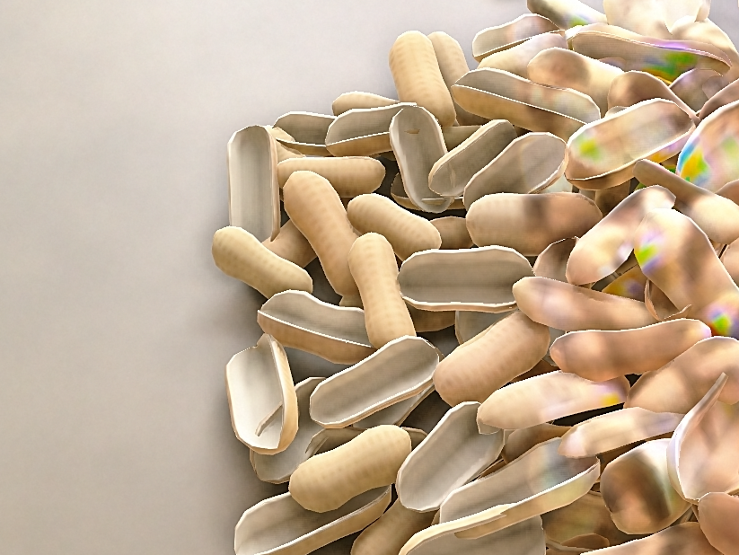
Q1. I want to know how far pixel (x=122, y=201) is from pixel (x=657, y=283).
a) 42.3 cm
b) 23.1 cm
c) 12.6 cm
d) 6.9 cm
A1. c

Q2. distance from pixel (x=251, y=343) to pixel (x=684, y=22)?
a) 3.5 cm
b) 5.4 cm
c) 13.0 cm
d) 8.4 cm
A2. c

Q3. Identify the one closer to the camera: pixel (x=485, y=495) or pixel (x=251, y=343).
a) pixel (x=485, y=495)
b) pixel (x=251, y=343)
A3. a

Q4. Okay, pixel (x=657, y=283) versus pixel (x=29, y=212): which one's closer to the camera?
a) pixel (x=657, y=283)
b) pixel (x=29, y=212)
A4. a

